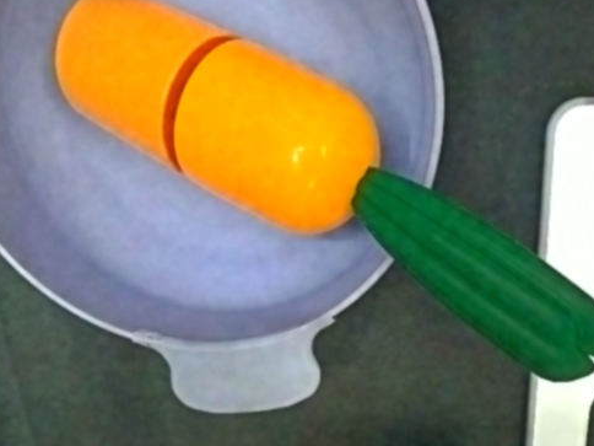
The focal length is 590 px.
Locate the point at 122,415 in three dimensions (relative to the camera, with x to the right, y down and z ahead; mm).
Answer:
(-65, 73, 223)

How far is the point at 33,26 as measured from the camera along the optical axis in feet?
0.578

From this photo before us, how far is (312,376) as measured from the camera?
0.153 m

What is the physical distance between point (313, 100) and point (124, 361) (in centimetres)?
13.3

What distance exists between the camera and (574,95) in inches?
7.03

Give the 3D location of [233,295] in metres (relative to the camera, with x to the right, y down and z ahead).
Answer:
(-0.019, 0.023, 0.183)

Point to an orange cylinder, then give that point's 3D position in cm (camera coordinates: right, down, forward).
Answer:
(131, 78), at (-3.6, -3.2, 14.6)

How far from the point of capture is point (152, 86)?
143mm

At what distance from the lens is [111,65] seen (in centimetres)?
14.9

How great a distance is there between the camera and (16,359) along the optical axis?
223 mm

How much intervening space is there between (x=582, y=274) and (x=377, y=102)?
0.086 metres

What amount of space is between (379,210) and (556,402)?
11.8cm

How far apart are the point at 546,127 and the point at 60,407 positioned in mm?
197

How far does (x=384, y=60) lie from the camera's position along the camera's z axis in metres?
0.171

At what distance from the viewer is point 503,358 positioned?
7.83 inches
